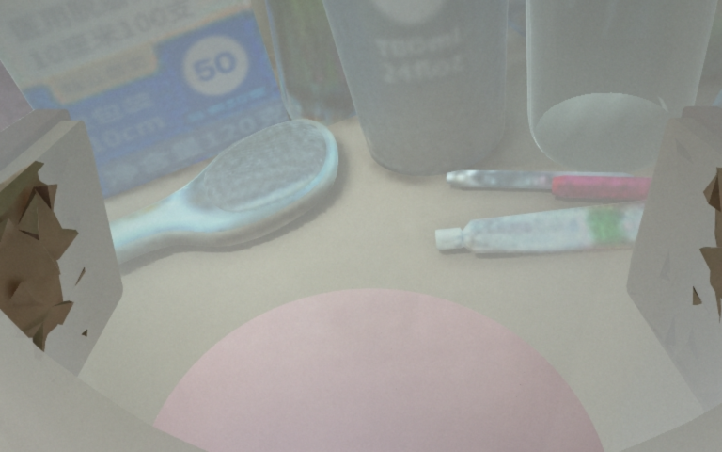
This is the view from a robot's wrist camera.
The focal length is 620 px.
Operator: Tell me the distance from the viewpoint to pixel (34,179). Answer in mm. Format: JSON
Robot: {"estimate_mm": 55}
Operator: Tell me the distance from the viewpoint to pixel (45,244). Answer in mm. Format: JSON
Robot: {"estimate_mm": 56}
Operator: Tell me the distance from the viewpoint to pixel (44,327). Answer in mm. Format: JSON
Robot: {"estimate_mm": 55}
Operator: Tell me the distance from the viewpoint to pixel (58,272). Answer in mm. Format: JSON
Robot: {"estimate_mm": 57}
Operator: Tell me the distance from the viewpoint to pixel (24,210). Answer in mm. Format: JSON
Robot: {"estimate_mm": 53}
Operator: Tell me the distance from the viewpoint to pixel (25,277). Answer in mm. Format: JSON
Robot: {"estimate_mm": 53}
